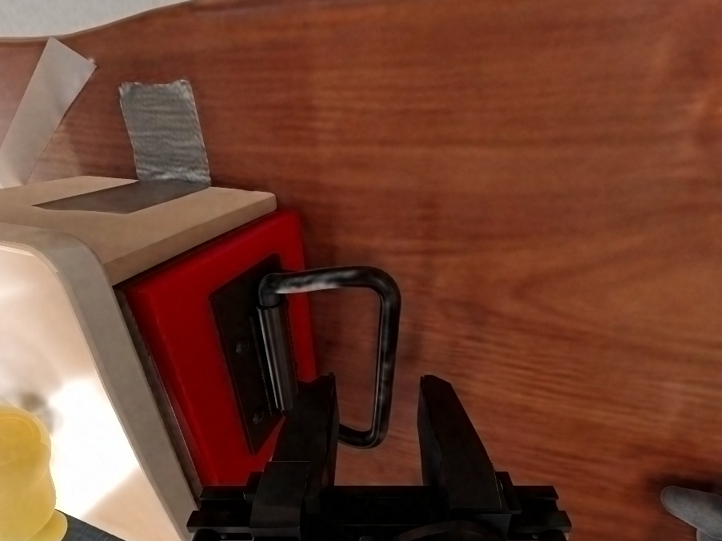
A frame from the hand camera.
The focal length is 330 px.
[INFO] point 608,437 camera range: 6in.
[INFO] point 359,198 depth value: 6in.
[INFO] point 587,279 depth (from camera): 5in.
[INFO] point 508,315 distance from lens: 6in.
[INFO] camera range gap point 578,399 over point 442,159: 1in.
